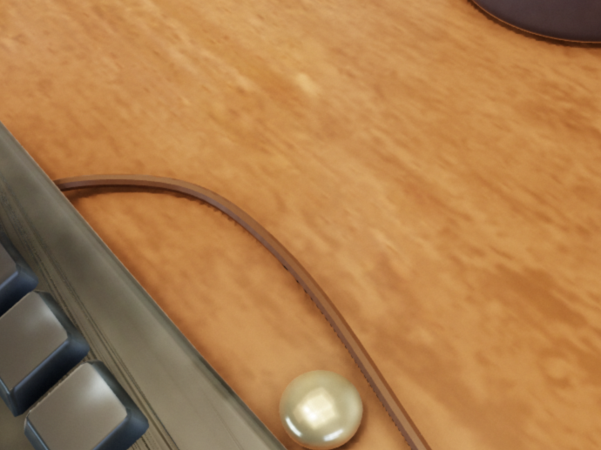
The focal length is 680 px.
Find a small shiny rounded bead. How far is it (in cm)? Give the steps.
Pixel: (334, 413)
Edge pixels: (279, 409), (362, 409)
Size in the image = 362 − 279 = 83 px
Actual size ≈ 1.7 cm
Distance = focal length × actual size ÷ size in the image = 680 × 1.7 ÷ 83 = 13.9 cm
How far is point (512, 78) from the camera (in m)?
0.203
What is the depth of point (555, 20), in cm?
20.4
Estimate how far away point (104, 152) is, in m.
0.188
